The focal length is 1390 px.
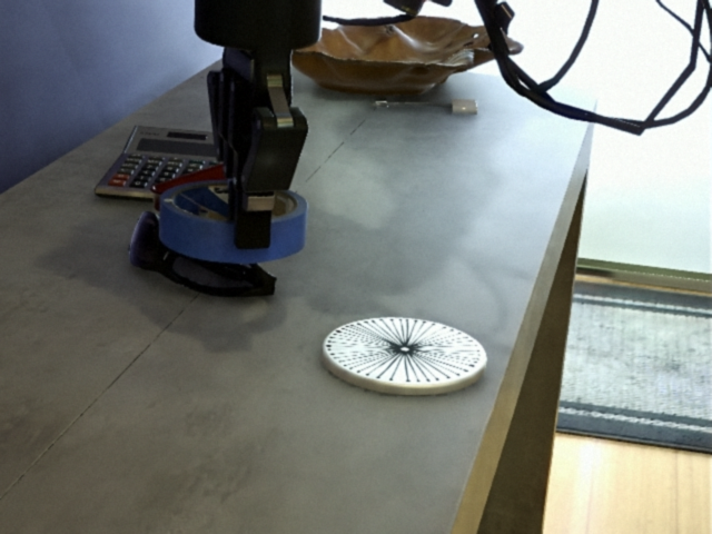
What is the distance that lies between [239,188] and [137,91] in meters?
0.699

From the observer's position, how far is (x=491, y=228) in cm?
113.4

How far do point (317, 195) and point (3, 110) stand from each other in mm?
274

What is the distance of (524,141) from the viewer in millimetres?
1387

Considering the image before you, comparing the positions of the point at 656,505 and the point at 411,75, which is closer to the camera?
the point at 411,75

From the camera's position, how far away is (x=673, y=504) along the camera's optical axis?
2235 millimetres

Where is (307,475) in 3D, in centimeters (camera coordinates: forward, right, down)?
(74.0, -2.6, 11.1)

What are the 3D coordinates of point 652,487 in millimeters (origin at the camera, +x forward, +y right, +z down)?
(2282, 487, 362)

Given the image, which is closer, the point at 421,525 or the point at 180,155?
the point at 421,525

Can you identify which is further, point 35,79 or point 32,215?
point 35,79

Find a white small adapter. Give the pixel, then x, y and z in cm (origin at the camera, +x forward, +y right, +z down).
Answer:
(455, 106), at (147.0, 10.5, -17.0)

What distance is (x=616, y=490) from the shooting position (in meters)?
2.268

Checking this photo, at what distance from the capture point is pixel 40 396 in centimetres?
80.7

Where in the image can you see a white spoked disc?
(395, 359)

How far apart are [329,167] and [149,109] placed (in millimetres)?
250

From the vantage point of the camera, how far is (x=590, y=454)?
93.59 inches

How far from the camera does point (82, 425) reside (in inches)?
30.60

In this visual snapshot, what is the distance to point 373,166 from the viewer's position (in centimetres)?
127.8

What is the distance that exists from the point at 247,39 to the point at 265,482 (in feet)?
0.805
